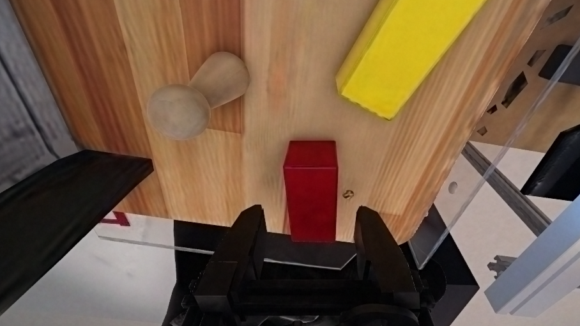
From the fingertips, the distance to point (393, 147) comes to 7 centimetres.
Point (335, 19) lies at roughly 11 centimetres from the camera.
For alignment with point (335, 19), the direction of travel is right.
